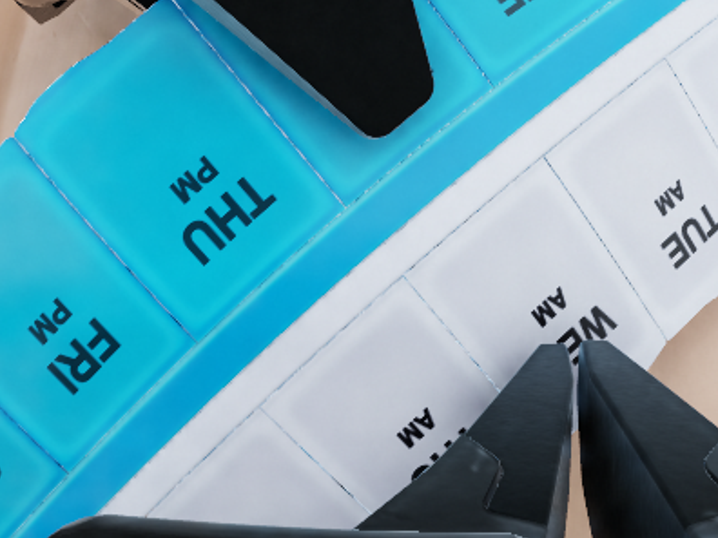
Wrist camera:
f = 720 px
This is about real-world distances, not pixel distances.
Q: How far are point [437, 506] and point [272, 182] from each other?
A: 50 millimeters
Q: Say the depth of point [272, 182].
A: 93 millimeters
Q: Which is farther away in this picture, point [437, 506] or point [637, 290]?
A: point [637, 290]
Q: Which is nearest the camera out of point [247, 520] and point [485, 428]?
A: point [485, 428]
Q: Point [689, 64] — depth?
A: 102 millimeters
